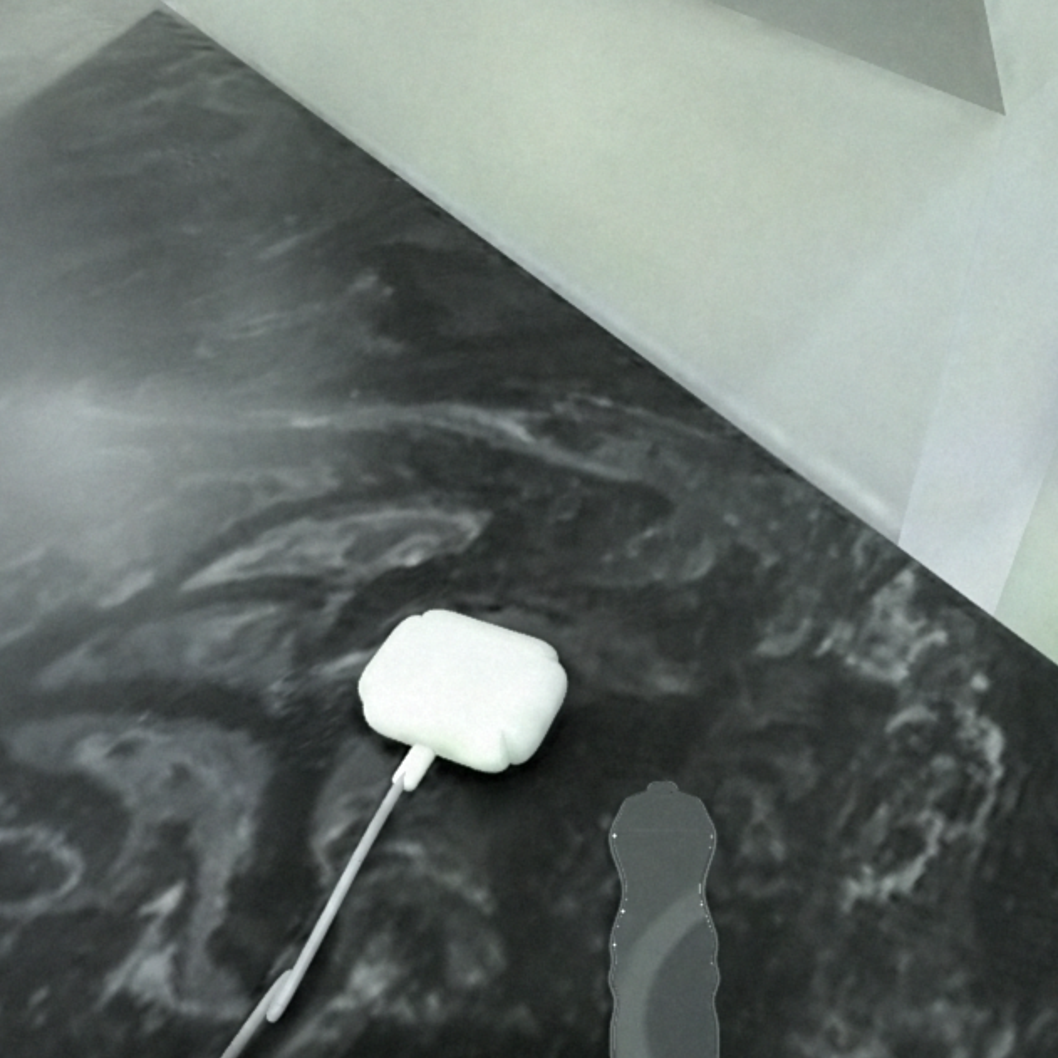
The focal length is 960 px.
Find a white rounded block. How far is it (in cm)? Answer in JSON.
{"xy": [485, 689], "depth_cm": 28.3}
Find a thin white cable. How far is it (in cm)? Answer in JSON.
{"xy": [290, 981], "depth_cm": 23.8}
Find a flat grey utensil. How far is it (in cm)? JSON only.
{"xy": [668, 866], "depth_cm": 25.3}
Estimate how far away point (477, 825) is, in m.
0.274
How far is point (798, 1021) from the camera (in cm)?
23.7
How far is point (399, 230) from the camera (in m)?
0.531
